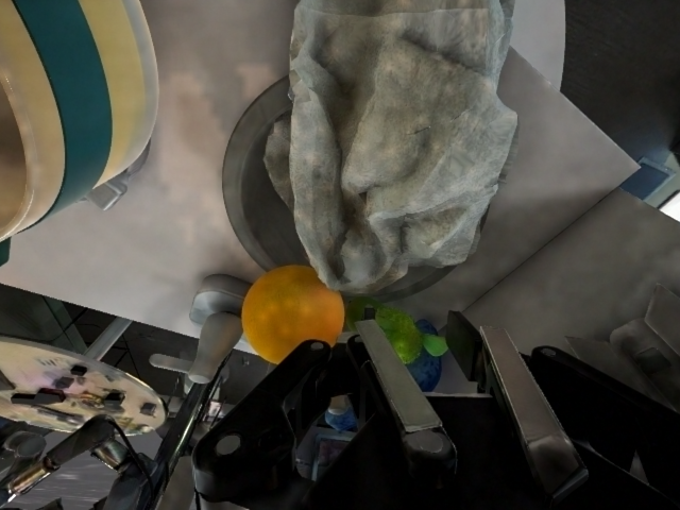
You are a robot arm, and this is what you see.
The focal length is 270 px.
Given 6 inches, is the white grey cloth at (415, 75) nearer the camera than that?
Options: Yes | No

Yes

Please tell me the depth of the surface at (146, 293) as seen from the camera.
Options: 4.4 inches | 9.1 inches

9.1 inches

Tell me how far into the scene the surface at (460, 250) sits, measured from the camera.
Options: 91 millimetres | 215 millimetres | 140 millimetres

140 millimetres

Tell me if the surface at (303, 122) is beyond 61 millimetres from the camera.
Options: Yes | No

Yes

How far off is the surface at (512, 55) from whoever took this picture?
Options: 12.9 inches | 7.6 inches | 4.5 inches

4.5 inches

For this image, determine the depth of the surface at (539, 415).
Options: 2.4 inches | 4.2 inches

2.4 inches

